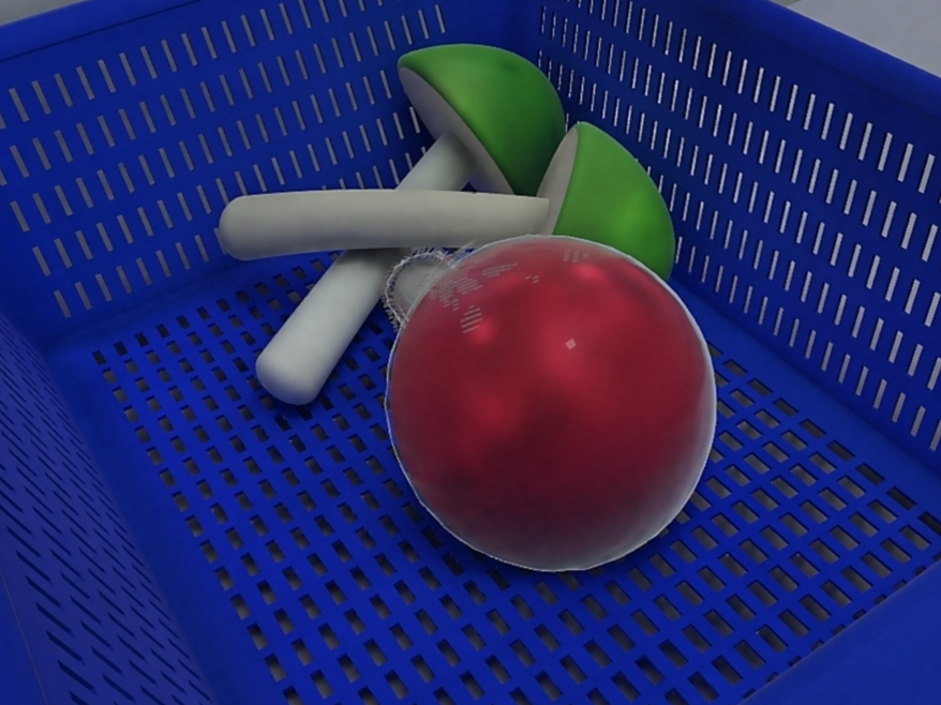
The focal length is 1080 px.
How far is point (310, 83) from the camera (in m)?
0.397
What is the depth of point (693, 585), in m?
0.286
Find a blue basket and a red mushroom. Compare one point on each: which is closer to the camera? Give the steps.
Blue basket: at (35, 573), depth ≈ 20.0 cm
Red mushroom: at (496, 422), depth ≈ 25.4 cm
Compare the depths: 20.0 < 25.4
Closer: blue basket
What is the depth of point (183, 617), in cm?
28.7
